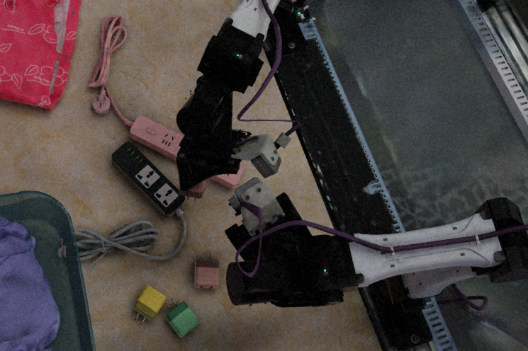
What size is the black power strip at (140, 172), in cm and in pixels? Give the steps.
Physical span ≈ 17.2 cm
Edges: (117, 149), (182, 214)
Apparent span = √((182 − 117)² + (214 − 149)²) = 92 px
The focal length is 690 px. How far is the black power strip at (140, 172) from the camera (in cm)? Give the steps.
Distance = focal length × physical span / apparent span = 690 × 17.2 / 92 = 129.0 cm
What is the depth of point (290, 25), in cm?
147.1
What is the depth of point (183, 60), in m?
1.44
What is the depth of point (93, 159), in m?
1.32
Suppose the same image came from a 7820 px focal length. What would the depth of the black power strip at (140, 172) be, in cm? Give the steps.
Distance = focal length × physical span / apparent span = 7820 × 17.2 / 92 = 1462.0 cm
